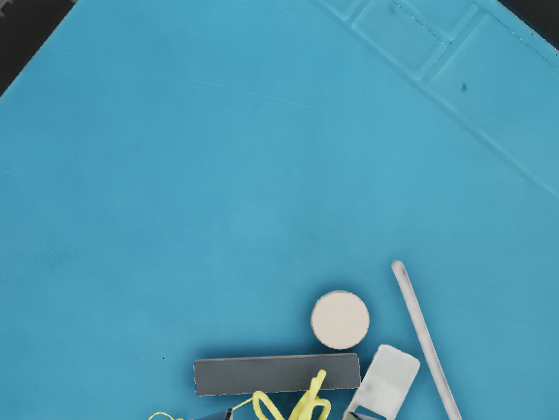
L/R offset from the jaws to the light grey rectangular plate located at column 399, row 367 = 3.4 cm to the right
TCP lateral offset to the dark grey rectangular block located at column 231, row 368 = 1.6 cm to the left
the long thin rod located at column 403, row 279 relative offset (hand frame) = 3.5 cm to the right; 3.5 cm up; 2.8 cm forward
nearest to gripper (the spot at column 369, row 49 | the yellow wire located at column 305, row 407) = The yellow wire located at column 305, row 407
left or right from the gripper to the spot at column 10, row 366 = Left
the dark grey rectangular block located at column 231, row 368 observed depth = 25.4 cm
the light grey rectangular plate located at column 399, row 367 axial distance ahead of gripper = 2.8 cm
